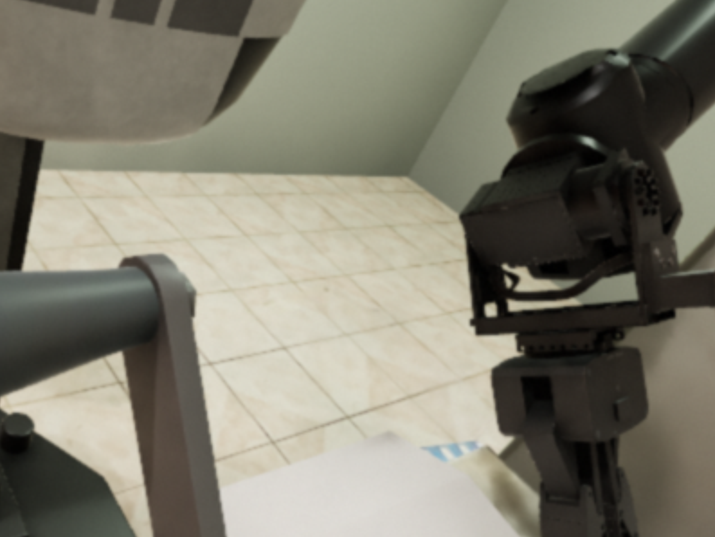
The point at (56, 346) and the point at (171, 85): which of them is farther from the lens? the point at (171, 85)
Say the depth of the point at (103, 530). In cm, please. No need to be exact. 88 centimetres
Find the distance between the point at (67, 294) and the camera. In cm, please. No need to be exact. 12 centimetres
